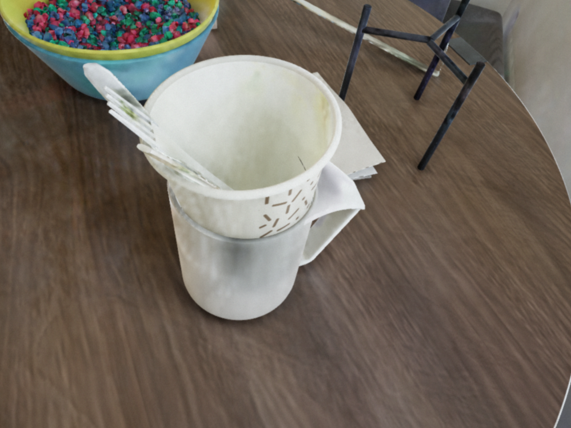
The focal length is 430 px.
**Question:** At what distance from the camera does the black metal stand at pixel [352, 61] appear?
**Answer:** 14.1 in

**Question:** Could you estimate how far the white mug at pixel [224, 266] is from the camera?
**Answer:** 8.6 in

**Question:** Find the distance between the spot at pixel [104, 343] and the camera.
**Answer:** 10.5 in

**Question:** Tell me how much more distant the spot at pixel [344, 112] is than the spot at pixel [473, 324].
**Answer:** 2.9 in

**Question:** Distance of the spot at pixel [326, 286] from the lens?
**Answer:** 12.0 in

